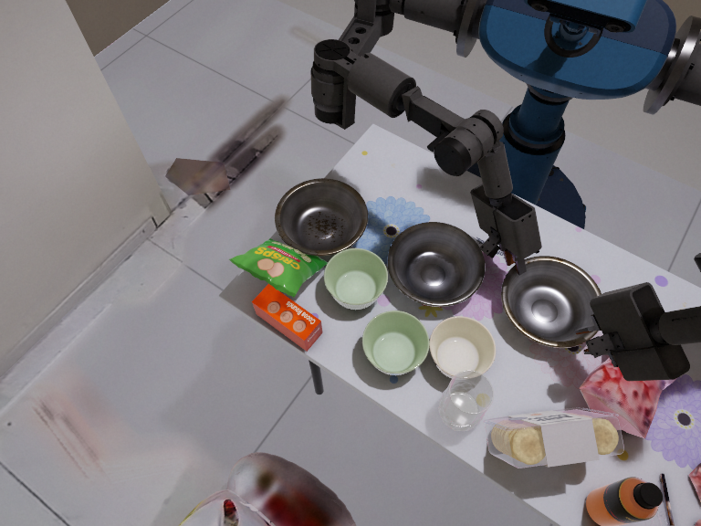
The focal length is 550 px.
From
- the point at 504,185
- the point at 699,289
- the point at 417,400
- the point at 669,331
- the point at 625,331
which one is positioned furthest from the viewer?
the point at 699,289

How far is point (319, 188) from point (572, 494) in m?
0.73

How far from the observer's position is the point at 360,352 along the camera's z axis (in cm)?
101.3

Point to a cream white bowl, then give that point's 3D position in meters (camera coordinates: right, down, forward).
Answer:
[465,345], at (0.211, 0.152, 1.012)

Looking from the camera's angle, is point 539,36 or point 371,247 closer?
point 539,36

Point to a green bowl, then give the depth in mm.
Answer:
(360, 275), 1086 mm

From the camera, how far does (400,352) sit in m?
1.01

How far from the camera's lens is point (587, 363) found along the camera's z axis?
3.283ft

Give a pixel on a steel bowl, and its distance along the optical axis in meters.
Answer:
(307, 215), 1.163 meters

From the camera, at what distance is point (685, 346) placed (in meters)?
1.02

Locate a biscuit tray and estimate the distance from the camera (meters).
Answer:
(566, 436), 0.806 meters

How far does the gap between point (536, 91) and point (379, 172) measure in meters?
0.40

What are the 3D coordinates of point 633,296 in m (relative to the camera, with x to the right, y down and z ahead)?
(0.405, 0.048, 0.787)

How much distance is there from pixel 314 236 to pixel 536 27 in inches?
21.95

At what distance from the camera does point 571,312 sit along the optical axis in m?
1.05

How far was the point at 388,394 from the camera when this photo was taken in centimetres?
97.4

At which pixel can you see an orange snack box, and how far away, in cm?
(309, 331), 97.7 cm

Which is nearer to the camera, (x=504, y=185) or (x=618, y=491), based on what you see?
(x=618, y=491)

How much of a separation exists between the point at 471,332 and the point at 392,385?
0.569 feet

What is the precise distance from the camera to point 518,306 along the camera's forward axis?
1056mm

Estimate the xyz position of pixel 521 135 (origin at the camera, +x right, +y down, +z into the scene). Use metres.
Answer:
(0.423, -0.315, 1.360)

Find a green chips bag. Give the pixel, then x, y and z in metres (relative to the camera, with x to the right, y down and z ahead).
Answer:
[277,262], at (-0.130, -0.001, 0.974)

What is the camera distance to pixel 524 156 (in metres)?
1.39
